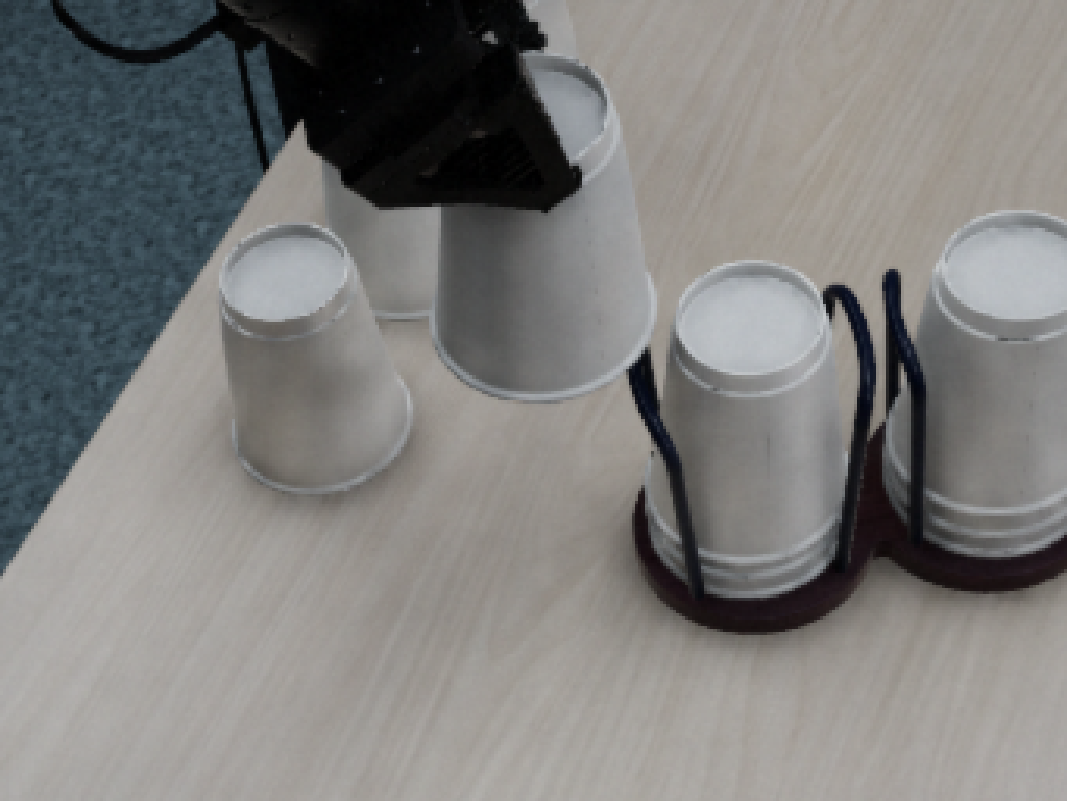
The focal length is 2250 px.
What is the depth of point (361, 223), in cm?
107.5
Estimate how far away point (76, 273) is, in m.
2.049
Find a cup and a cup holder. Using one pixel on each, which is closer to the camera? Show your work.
Cup: at (577, 283), depth ≈ 81.9 cm
Cup holder: at (883, 530), depth ≈ 99.3 cm
Comparison: 81.9 < 99.3
Closer: cup
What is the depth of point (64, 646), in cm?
105.1
